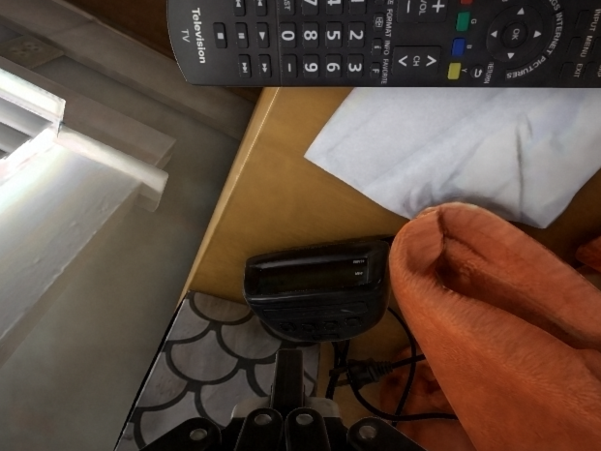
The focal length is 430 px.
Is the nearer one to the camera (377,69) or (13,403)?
(377,69)

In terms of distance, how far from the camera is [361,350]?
360 millimetres

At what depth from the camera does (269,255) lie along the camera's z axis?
30.1 cm

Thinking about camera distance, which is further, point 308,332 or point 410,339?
point 410,339

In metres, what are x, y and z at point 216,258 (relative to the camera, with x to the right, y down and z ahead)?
(-0.062, 0.025, 0.318)

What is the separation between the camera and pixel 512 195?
246mm

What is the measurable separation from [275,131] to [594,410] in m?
0.225

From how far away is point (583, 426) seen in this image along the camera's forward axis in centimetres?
22.4

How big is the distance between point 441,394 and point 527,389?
0.338 ft

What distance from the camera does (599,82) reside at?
19.9 cm

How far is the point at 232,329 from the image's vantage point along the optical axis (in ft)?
1.044

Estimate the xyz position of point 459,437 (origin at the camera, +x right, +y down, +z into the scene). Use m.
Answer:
(0.121, 0.162, 0.325)

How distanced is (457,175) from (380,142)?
4.8 cm

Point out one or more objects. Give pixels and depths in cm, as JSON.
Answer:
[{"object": "black power cord", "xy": [376, 370], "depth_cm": 33.3}, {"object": "black alarm clock", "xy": [291, 279], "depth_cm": 28.4}]

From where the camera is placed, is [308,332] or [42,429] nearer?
[308,332]

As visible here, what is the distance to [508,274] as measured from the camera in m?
0.259

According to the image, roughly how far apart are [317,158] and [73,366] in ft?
1.112

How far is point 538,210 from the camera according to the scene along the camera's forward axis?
0.247 m
